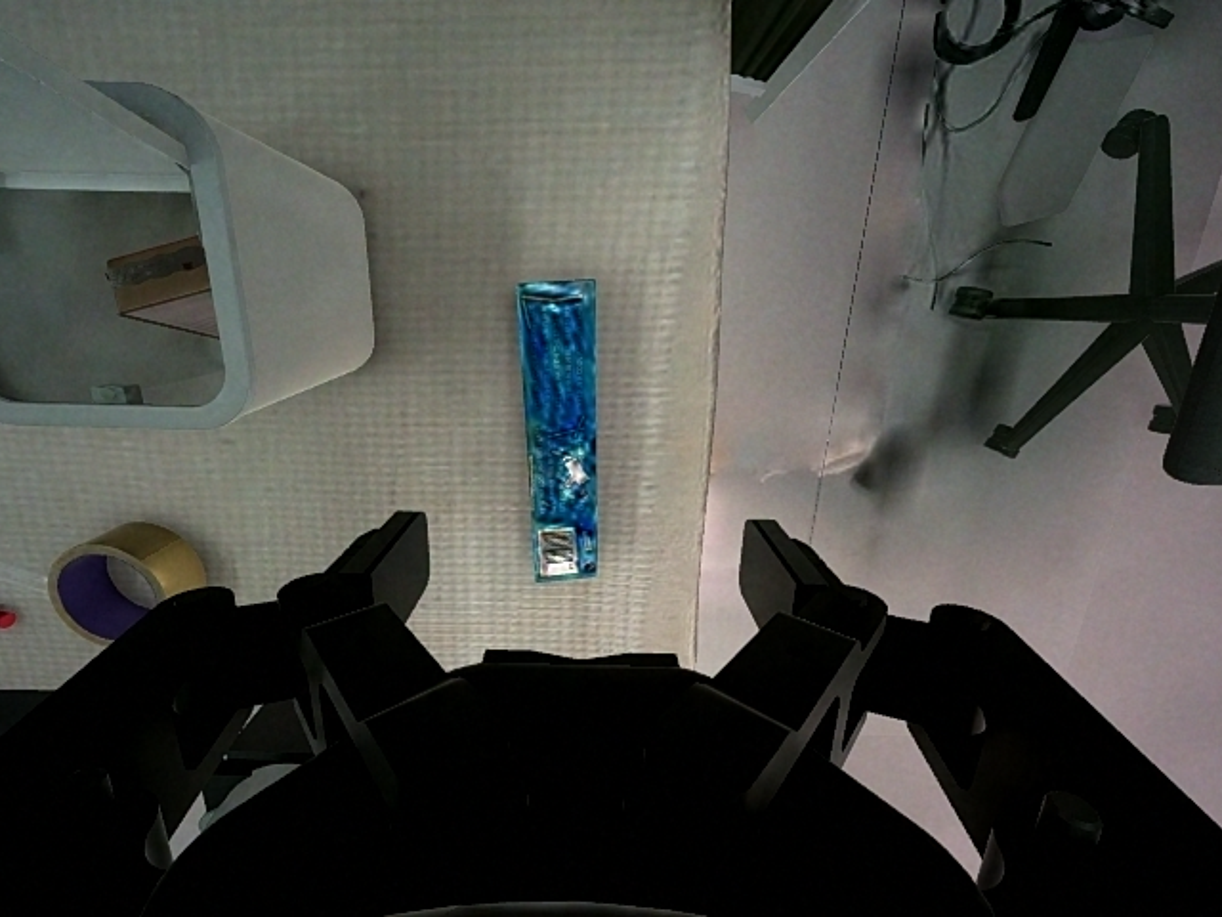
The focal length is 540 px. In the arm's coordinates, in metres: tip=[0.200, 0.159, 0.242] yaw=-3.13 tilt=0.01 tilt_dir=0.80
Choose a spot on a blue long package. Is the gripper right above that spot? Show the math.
Blue long package: pixel (558, 438)
Going straight down, the gripper lands at: (591, 399)
Error right in the picture ≈ -0.022 m
Error up in the picture ≈ -0.028 m
Picture right, in the arm's axes = (cos(yaw), sin(yaw)) = (cos(-3.13), sin(-3.13)) = (-1.000, -0.012)
Picture up, in the arm's axes = (-sin(yaw), cos(yaw)) = (0.012, -1.000)
Move = error right × picture right + error up × picture up = -0.022 × (-1.000, -0.012) + (-0.028) × (0.012, -1.000) = (0.022, 0.028) m
Goal = tip + move = (0.200, 0.159) + (0.022, 0.028) = (0.222, 0.187) m
Length of the move = √(0.022² + 0.028²) = 0.036 m
Lined up (within 0.02 m)? 0.036 ≥ 0.02, so no
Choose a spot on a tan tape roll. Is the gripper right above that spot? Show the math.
Tan tape roll: pixel (147, 553)
Going straight down, the gripper lands at: (591, 399)
Error right in the picture ≈ -0.341 m
Error up in the picture ≈ -0.132 m
Picture right, in the arm's axes = (cos(yaw), sin(yaw)) = (cos(-3.13), sin(-3.13)) = (-1.000, -0.012)
Picture up, in the arm's axes = (-sin(yaw), cos(yaw)) = (0.012, -1.000)
Move = error right × picture right + error up × picture up = -0.341 × (-1.000, -0.012) + (-0.132) × (0.012, -1.000) = (0.339, 0.136) m
Goal = tip + move = (0.200, 0.159) + (0.339, 0.136) = (0.539, 0.295) m
Length of the move = √(0.339² + 0.136²) = 0.365 m
Lined up (within 0.02 m)? 0.365 ≥ 0.02, so no
